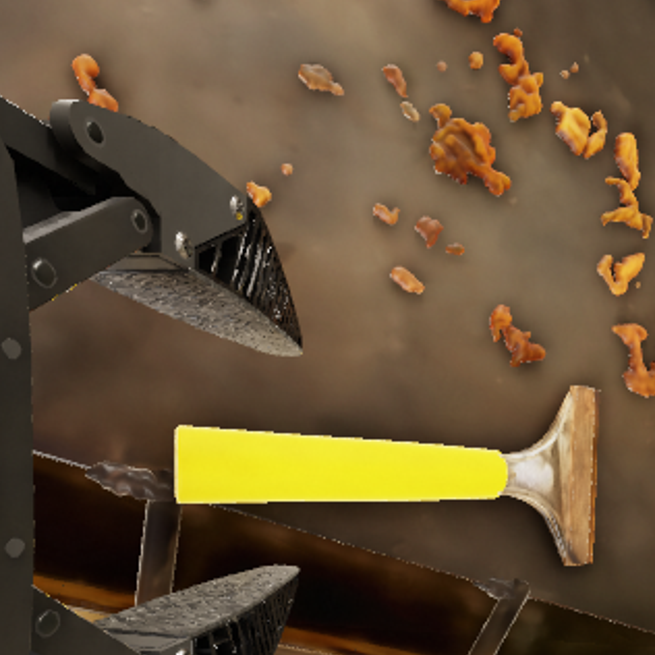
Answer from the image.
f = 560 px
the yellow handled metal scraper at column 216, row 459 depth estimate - 22cm
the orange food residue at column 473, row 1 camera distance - 32cm
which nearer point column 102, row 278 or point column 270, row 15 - point column 102, row 278
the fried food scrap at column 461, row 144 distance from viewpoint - 30cm
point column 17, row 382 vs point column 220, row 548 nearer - point column 17, row 382
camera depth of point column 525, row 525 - 27cm
